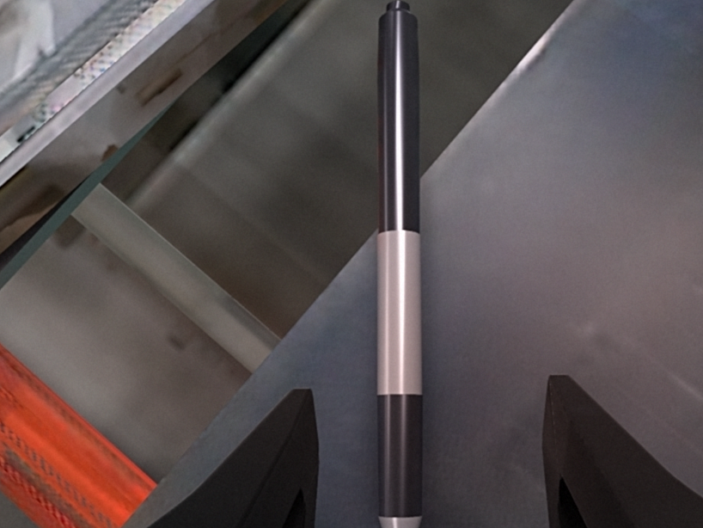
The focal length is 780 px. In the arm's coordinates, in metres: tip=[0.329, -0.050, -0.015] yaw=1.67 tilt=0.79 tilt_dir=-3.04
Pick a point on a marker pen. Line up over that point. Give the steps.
Marker pen: pixel (405, 452)
Going straight down, the gripper lands at: (429, 422)
Offset right in the image: about -0.006 m
Offset up in the image: about -0.006 m
Image right, in the arm's axes = (cos(yaw), sin(yaw)) = (cos(1.67), sin(1.67)) = (-0.099, 0.995)
Image up, in the arm's axes = (-sin(yaw), cos(yaw)) = (-0.995, -0.099)
Move = offset right * image right + offset up * image up = -0.006 * (-0.099, 0.995) + (-0.006) * (-0.995, -0.099) = (0.007, -0.005) m
New position = tip + move = (0.329, -0.050) + (0.007, -0.005) = (0.336, -0.055) m
Length of the move = sqrt(0.007^2 + (-0.005)^2) = 0.009 m
Lined up before the move (within 0.02 m)? 0.009 < 0.02, so yes
